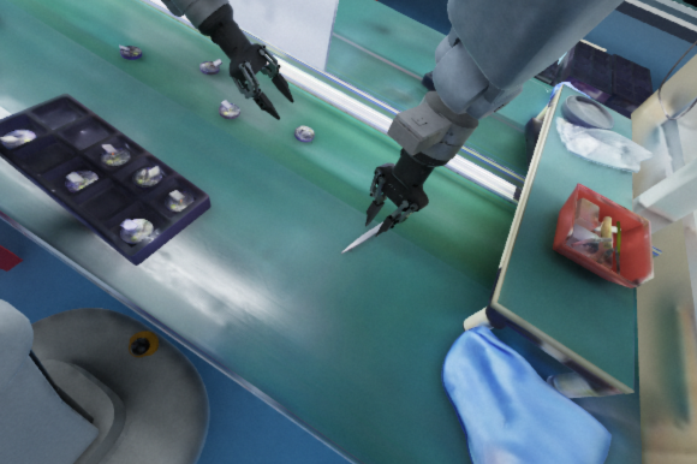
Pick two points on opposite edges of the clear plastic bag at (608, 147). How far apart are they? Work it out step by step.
Real size ≈ 19.7 cm
Edges: (557, 132), (645, 159)
Apparent size = √((645 - 557)² + (159 - 132)²) = 92 px
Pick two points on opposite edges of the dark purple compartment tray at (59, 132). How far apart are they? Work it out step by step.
Real size ≈ 15.7 cm
Edges: (62, 206), (122, 132)
Apparent size = √((122 - 62)² + (206 - 132)²) = 95 px
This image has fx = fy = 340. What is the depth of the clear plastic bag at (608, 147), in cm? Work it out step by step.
Distance from the camera = focal length × real size / apparent size = 340 × 19.7 / 92 = 72.8 cm
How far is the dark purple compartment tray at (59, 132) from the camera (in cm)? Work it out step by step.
Distance from the camera = focal length × real size / apparent size = 340 × 15.7 / 95 = 56.2 cm
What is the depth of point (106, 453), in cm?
70.4
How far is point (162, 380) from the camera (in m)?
0.813
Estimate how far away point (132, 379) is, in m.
0.799
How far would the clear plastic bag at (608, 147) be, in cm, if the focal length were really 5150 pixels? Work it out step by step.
Distance from the camera = focal length × real size / apparent size = 5150 × 19.7 / 92 = 1102.8 cm
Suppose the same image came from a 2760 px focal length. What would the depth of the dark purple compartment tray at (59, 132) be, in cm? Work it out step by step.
Distance from the camera = focal length × real size / apparent size = 2760 × 15.7 / 95 = 456.1 cm
